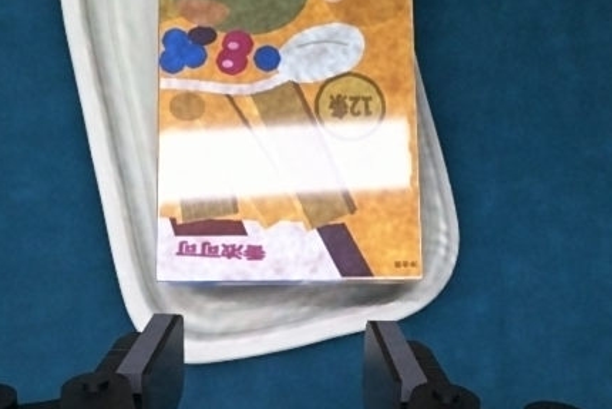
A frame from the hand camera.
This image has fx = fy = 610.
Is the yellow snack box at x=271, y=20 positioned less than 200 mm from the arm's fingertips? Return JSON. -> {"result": true}
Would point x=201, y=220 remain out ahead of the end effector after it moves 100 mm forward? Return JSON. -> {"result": false}
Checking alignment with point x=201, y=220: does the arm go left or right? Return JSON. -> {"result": "left"}
